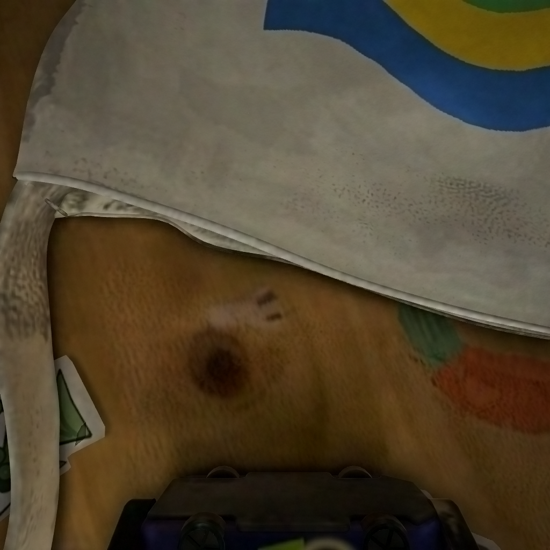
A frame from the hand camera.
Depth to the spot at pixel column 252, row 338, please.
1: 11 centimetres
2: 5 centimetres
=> 1
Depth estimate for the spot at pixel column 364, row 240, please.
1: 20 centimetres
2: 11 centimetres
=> 2
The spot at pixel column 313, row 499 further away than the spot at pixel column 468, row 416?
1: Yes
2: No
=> 2
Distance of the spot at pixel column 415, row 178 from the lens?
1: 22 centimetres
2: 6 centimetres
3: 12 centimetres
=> 3
